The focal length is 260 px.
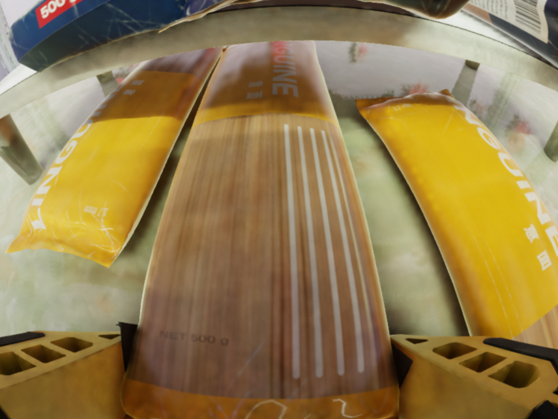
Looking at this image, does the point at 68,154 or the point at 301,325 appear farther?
the point at 68,154

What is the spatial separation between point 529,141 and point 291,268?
9.78 inches

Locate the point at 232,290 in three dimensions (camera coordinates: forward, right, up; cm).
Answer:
(6.9, -1.3, -2.3)

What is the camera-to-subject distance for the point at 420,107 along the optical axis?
12.3cm

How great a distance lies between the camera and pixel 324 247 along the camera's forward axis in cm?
7.9

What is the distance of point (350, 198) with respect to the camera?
94 millimetres

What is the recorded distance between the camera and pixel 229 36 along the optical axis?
68 millimetres

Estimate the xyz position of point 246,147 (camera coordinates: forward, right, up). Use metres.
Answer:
(0.103, -0.014, 0.026)

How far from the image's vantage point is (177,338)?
6.2cm

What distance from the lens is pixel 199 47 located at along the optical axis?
7.0cm

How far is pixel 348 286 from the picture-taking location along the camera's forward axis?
2.86 inches

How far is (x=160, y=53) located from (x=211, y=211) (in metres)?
0.058

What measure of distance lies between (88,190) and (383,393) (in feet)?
0.443

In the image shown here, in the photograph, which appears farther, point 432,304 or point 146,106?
point 146,106

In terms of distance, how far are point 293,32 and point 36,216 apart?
13.7 centimetres

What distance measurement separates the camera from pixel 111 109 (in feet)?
0.412

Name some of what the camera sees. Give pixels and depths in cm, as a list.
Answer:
- pasta bag (301,345): 6.1 cm

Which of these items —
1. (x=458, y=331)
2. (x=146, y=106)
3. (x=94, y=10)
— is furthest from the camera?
(x=146, y=106)
